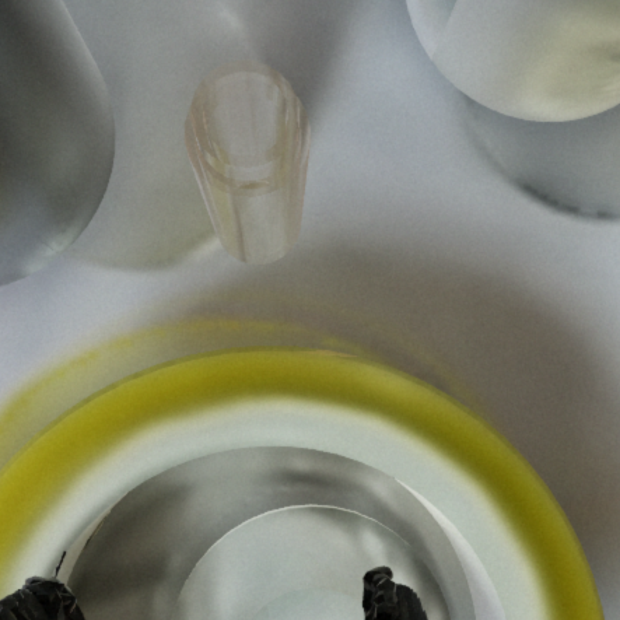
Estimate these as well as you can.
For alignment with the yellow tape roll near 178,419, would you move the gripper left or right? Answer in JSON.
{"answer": "left"}
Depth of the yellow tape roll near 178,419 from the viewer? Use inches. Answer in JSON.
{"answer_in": 6.9}
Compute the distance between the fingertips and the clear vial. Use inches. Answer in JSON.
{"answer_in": 3.5}
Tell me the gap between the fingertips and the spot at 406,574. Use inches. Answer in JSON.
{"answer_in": 3.6}
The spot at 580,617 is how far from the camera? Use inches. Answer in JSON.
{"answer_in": 7.1}
